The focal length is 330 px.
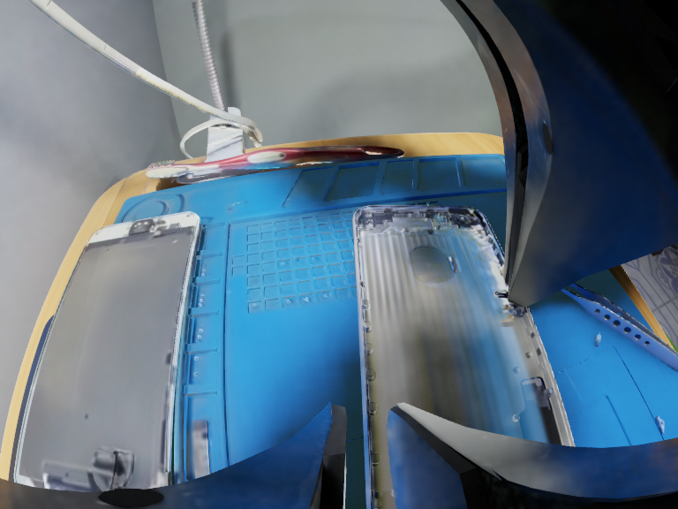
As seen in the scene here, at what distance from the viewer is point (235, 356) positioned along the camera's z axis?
0.411 ft

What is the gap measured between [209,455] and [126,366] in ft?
0.149

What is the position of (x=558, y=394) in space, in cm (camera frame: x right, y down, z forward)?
(8.4, 5.4, 10.1)

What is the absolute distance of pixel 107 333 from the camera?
0.370 feet

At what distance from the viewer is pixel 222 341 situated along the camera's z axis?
5.00 inches

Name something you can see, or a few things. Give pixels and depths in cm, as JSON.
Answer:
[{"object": "gooseneck lamp", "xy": [201, 18], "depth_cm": 17.8}, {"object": "phone screen assembly", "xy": [127, 413], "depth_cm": 9.0}]

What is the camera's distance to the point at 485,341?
12.6 centimetres

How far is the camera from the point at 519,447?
3.4 cm

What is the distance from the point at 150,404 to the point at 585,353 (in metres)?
0.180

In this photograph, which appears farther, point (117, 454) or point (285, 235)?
point (285, 235)

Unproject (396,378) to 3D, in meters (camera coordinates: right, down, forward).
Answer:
(0.021, 0.046, 0.116)

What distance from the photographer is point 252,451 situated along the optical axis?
0.098m

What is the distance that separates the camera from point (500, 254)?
15.7cm

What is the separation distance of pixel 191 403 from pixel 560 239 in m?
0.138

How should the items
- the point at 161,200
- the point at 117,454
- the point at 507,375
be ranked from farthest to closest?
1. the point at 161,200
2. the point at 507,375
3. the point at 117,454

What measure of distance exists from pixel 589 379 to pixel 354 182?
0.580ft

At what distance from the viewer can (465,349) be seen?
0.406 feet

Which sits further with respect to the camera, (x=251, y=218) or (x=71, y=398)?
(x=251, y=218)
